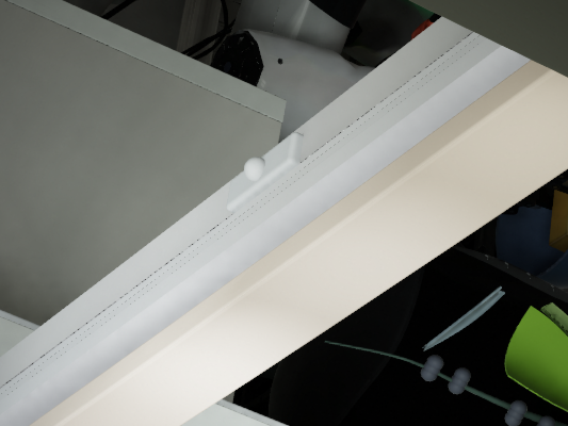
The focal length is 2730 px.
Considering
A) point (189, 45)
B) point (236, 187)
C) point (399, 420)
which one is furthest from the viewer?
point (189, 45)

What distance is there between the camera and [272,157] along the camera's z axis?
1162 millimetres

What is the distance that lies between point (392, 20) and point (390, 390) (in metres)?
0.917

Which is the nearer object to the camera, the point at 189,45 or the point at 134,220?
the point at 134,220

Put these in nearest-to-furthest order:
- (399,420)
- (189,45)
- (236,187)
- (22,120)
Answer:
(236,187) < (22,120) < (399,420) < (189,45)

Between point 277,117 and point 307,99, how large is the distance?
36.1cm

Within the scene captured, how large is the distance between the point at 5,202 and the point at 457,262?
41.2cm

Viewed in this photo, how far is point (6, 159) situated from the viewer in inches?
68.73

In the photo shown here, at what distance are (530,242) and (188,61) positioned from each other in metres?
0.664

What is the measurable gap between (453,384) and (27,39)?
0.439 meters

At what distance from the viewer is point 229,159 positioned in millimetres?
1838

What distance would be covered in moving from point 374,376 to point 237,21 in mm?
478

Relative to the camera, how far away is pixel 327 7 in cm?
231.0

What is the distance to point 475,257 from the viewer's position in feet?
6.663

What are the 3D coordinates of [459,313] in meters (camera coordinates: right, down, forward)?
(0.128, 0.073, 1.988)

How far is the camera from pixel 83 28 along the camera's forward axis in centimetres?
181.7

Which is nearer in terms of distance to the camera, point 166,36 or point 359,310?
point 359,310

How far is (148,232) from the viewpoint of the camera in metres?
1.781

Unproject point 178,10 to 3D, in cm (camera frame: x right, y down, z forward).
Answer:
(-13.6, -26.2, 352.5)

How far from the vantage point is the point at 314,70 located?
2238mm

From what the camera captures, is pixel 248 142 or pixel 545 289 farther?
pixel 545 289

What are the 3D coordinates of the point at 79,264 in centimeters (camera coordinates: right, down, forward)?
(-13.1, 3.3, 174.4)

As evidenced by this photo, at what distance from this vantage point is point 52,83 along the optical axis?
1.787 meters
